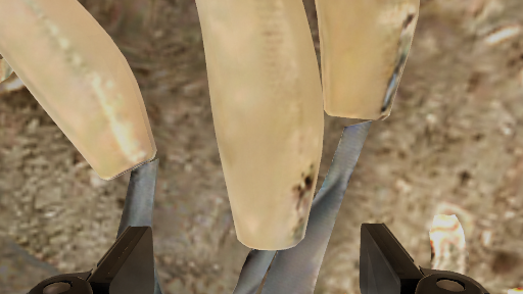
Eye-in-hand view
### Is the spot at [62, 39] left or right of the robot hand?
left

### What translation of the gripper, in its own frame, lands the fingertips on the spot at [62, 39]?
left: 7.9 cm; up: 6.8 cm; forward: 5.4 cm

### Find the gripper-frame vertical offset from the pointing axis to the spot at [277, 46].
up: 6.4 cm

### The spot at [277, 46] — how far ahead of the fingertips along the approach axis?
4.2 cm

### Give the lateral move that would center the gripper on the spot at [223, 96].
left: 1.4 cm

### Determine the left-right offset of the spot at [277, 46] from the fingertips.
right: 0.7 cm

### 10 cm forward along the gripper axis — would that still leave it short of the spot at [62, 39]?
nope

